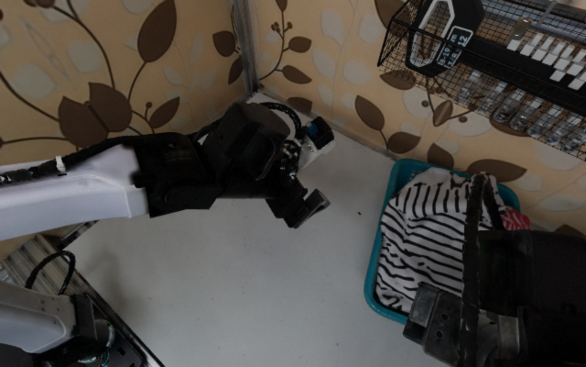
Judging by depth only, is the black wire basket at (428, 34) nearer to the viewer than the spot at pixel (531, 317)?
No
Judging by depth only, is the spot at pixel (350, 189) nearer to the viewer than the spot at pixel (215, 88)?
Yes
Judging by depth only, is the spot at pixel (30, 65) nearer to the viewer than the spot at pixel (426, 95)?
Yes
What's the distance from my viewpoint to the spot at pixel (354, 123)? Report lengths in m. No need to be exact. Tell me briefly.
Its depth is about 0.83 m.
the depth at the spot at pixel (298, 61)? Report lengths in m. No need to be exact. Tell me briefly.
The spot at pixel (298, 61) sits about 0.81 m away.
